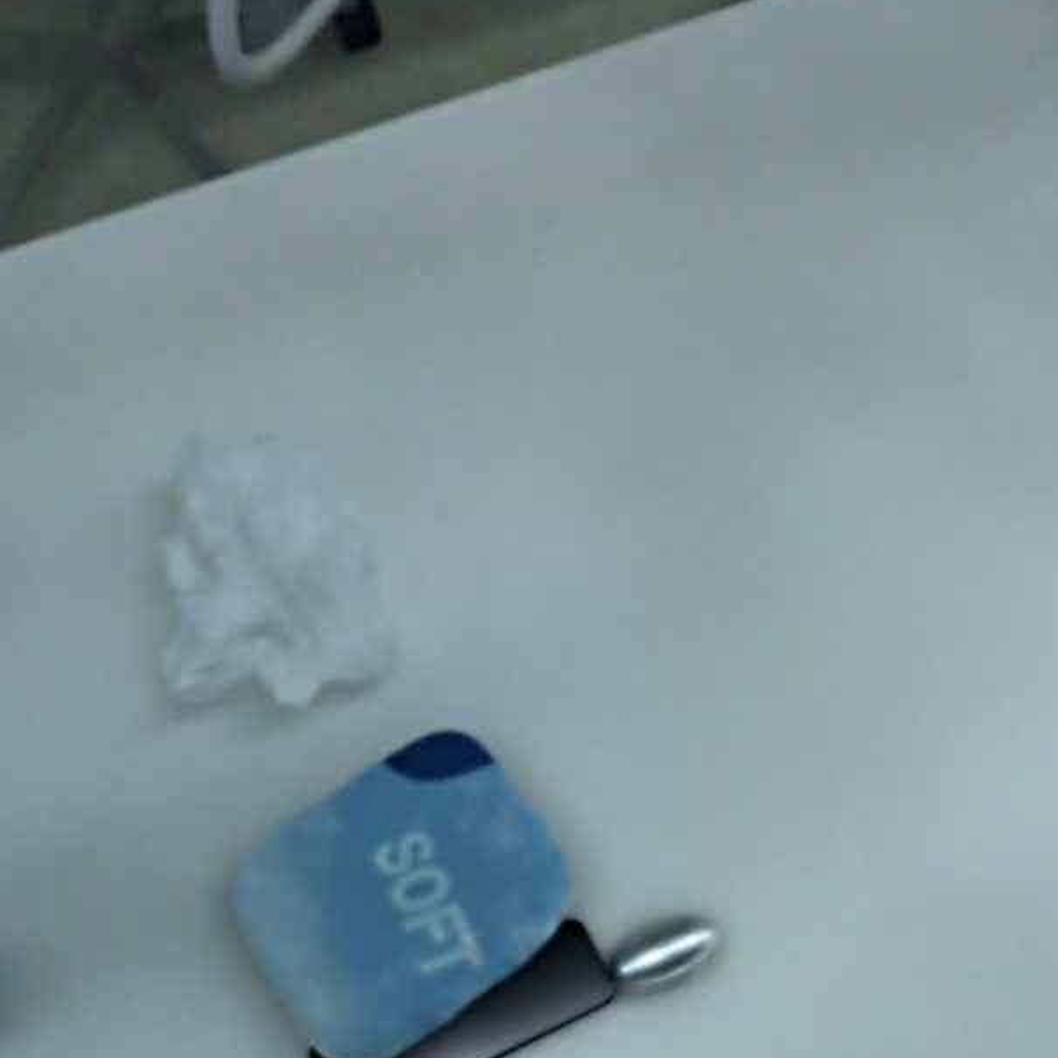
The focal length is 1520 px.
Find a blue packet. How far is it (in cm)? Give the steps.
Location: (438, 891)
Edges: (274, 982), (533, 810)
Apparent size = sqrt((533 - 274)^2 + (982 - 810)^2) = 311 px
Physical size: about 14.2 cm
Distance from the camera = focal length * physical size / apparent size = 1520 * 14.2 / 311 = 69.4 cm
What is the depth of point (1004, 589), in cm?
80.3
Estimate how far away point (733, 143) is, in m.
0.89
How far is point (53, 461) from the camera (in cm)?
81.5
